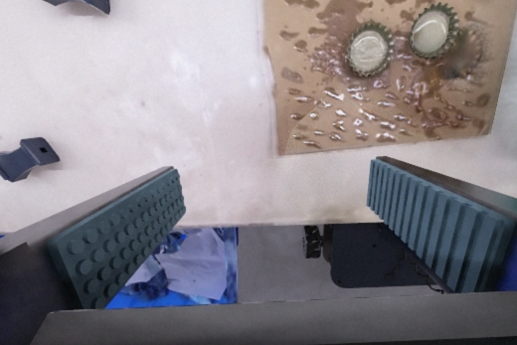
my fingertips and the bottle cap located at [364, 45]: how far apart?
Answer: 114 mm
Which side of the fingers is the surface at [291, 3] on, and how far over?
Answer: 12 mm right
Relative move from jaws to the surface at [349, 112]?
Answer: 57 mm right, 32 mm up, 66 mm forward
